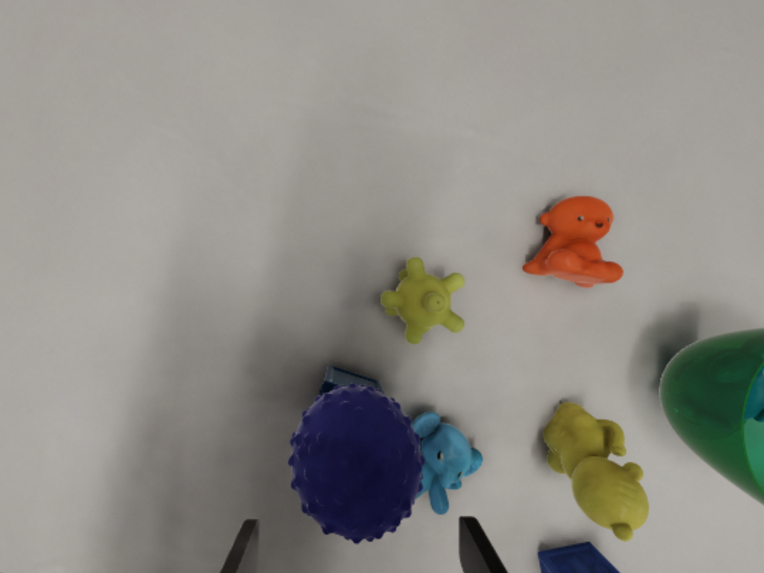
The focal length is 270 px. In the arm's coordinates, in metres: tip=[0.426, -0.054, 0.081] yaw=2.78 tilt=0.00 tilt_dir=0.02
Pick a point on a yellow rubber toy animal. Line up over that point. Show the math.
Yellow rubber toy animal: at (624, 513)
Spot straight below the gripper: (358, 500)
Gap right in the image ≈ 0.188 m
Gap up in the image ≈ -0.050 m
Image right, in the arm's axes = (cos(yaw), sin(yaw)) = (cos(2.78), sin(2.78)) = (-0.935, 0.354)
Image up, in the arm's axes = (-sin(yaw), cos(yaw)) = (-0.354, -0.935)
Move = gap right × image right + gap up × image up = 0.188 × (-0.935, 0.354) + (-0.050) × (-0.354, -0.935) = (-0.158, 0.113) m
Goal = tip + move = (0.426, -0.054) + (-0.158, 0.113) = (0.268, 0.059) m
Length of the move = √((-0.158)² + 0.113²) = 0.194 m
Lined up before the move (within 0.02 m)? 0.194 ≥ 0.02, so no
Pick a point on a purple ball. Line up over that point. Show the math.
Purple ball: at (359, 430)
Spot straight below the gripper: (358, 500)
Gap right in the image ≈ 0.002 m
Gap up in the image ≈ 0.029 m
Image right, in the arm's axes = (cos(yaw), sin(yaw)) = (cos(2.78), sin(2.78)) = (-0.935, 0.354)
Image up, in the arm's axes = (-sin(yaw), cos(yaw)) = (-0.354, -0.935)
Move = gap right × image right + gap up × image up = 0.002 × (-0.935, 0.354) + 0.029 × (-0.354, -0.935) = (-0.012, -0.026) m
Goal = tip + move = (0.426, -0.054) + (-0.012, -0.026) = (0.414, -0.080) m
Length of the move = √((-0.012)² + (-0.026)²) = 0.029 m
Lined up before the move (within 0.02 m)? 0.029 ≥ 0.02, so no
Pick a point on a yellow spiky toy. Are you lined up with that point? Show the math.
Yellow spiky toy: at (413, 299)
Spot straight below the gripper: (358, 500)
Gap right in the image ≈ 0.050 m
Gap up in the image ≈ 0.100 m
Image right, in the arm's axes = (cos(yaw), sin(yaw)) = (cos(2.78), sin(2.78)) = (-0.935, 0.354)
Image up, in the arm's axes = (-sin(yaw), cos(yaw)) = (-0.354, -0.935)
Move = gap right × image right + gap up × image up = 0.050 × (-0.935, 0.354) + 0.100 × (-0.354, -0.935) = (-0.082, -0.076) m
Goal = tip + move = (0.426, -0.054) + (-0.082, -0.076) = (0.344, -0.130) m
Length of the move = √((-0.082)² + (-0.076)²) = 0.112 m
Lined up (within 0.02 m)? 0.112 ≥ 0.02, so no
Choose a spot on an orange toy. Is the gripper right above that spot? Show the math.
Orange toy: at (567, 255)
Spot straight below the gripper: (358, 500)
Gap right in the image ≈ 0.181 m
Gap up in the image ≈ 0.136 m
Image right, in the arm's axes = (cos(yaw), sin(yaw)) = (cos(2.78), sin(2.78)) = (-0.935, 0.354)
Image up, in the arm's axes = (-sin(yaw), cos(yaw)) = (-0.354, -0.935)
Move = gap right × image right + gap up × image up = 0.181 × (-0.935, 0.354) + 0.136 × (-0.354, -0.935) = (-0.217, -0.063) m
Goal = tip + move = (0.426, -0.054) + (-0.217, -0.063) = (0.209, -0.117) m
Length of the move = √((-0.217)² + (-0.063)²) = 0.226 m
Lined up (within 0.02 m)? 0.226 ≥ 0.02, so no
